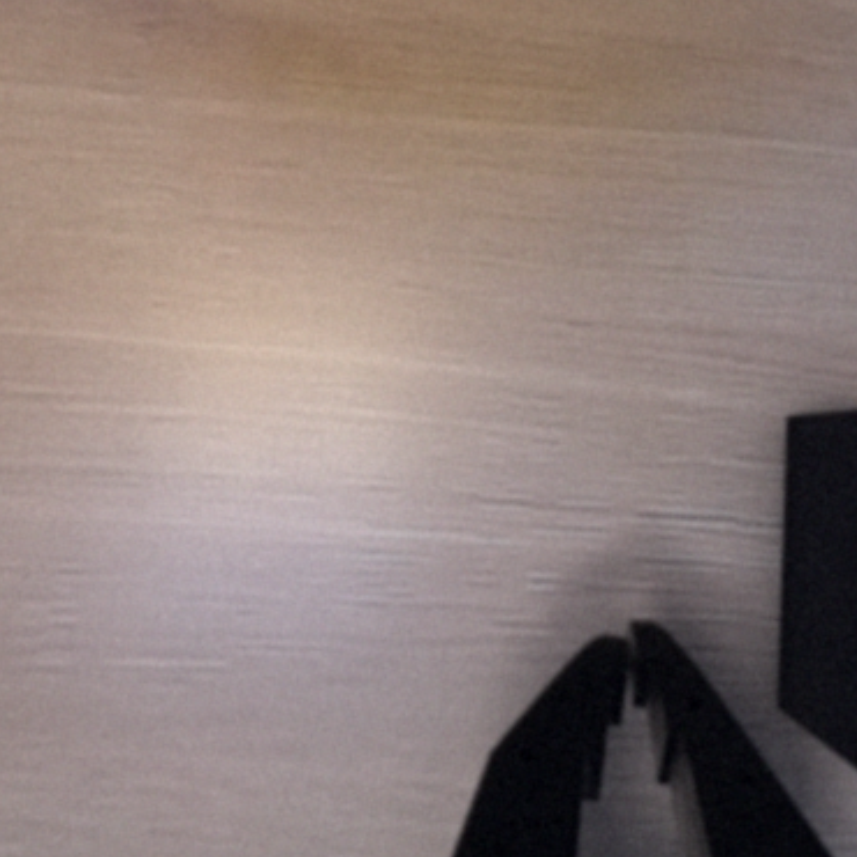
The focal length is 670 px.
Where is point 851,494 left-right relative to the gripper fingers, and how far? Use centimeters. The sideways correction needed to align the end effector with point 851,494 is 6.7 cm to the right.
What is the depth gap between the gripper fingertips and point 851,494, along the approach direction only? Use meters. Moving straight along its axis, the tool tip reaches the level of point 851,494 after 0.036 m.
